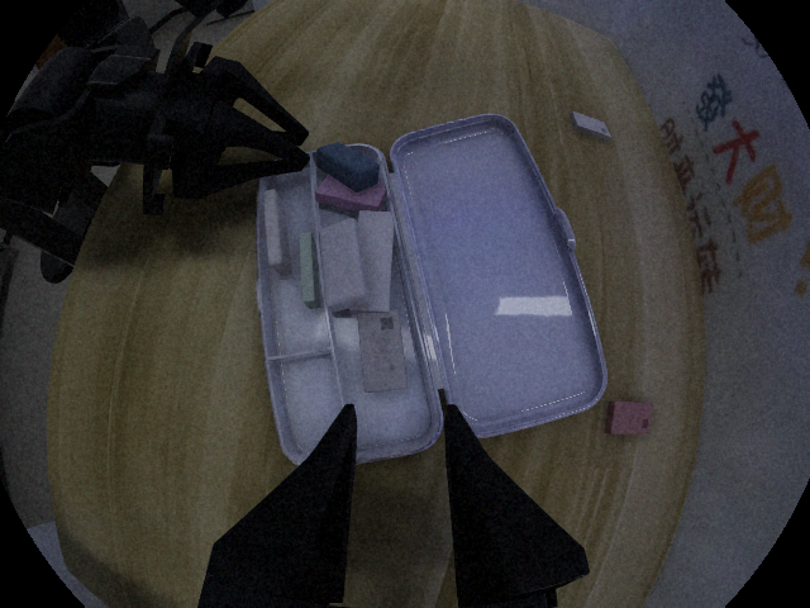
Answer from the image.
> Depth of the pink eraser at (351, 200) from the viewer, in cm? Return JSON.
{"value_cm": 17.7}
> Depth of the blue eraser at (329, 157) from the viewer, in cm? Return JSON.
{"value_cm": 17.4}
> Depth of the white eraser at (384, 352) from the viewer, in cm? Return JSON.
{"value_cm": 16.2}
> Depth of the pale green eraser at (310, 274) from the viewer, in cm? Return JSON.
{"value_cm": 16.3}
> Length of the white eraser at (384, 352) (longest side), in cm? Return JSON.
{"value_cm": 4.3}
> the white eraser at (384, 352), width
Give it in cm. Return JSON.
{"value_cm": 2.3}
